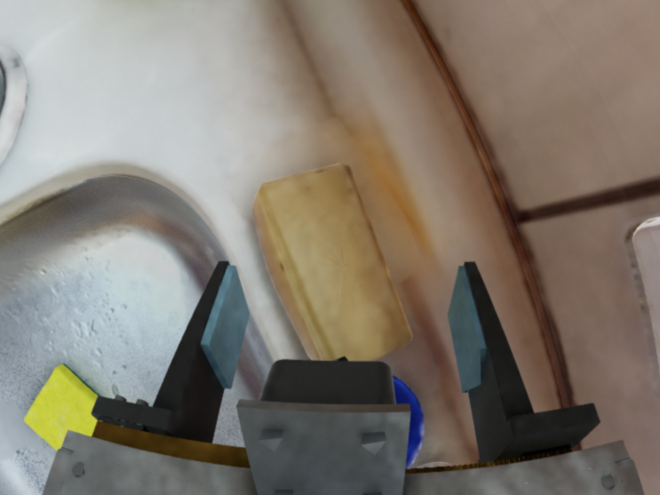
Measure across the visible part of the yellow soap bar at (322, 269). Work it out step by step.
True size ≈ 5.4 cm
Edges: (274, 288), (380, 248)
Size in pixels = √((380 - 274)² + (288 - 248)²) = 113 px
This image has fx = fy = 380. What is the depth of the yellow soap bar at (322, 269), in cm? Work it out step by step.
Depth = focal length · true size / size in pixels = 380 · 5.4 / 113 = 18.2 cm
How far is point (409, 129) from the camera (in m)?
0.18
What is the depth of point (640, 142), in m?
0.10
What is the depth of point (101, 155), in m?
0.17
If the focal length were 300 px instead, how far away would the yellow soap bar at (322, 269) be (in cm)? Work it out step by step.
Depth = focal length · true size / size in pixels = 300 · 5.4 / 113 = 14.3 cm
